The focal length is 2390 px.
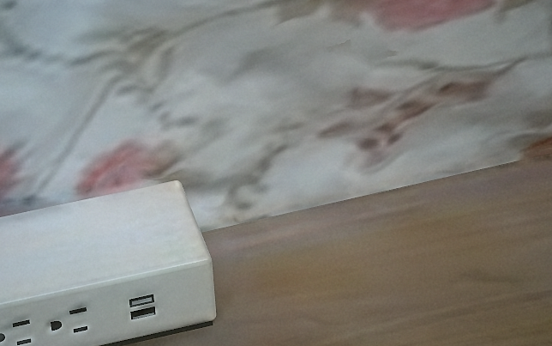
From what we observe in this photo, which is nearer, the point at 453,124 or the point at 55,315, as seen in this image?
the point at 55,315

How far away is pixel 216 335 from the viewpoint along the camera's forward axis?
1260 millimetres

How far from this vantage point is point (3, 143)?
1242 mm

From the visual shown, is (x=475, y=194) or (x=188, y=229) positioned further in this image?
(x=475, y=194)

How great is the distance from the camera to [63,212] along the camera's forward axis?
1270mm

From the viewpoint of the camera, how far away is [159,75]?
1239 millimetres

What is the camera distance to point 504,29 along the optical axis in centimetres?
124.5

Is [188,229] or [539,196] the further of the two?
[539,196]

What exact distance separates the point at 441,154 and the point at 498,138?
33 mm

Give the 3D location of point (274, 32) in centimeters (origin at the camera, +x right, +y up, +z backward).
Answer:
(-0.1, 7.1, -121.5)

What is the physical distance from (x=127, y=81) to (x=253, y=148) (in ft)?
0.299

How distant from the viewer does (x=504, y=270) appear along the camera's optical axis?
1.290 metres

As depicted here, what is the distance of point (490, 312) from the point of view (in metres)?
1.265

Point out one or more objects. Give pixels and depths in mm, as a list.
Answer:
- white power strip (84, 297): 1227 mm

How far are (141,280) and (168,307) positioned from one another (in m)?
0.026

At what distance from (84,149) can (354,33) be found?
0.522ft

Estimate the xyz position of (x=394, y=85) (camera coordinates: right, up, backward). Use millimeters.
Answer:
(63, 46, -1265)

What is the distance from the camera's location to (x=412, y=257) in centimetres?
130.0
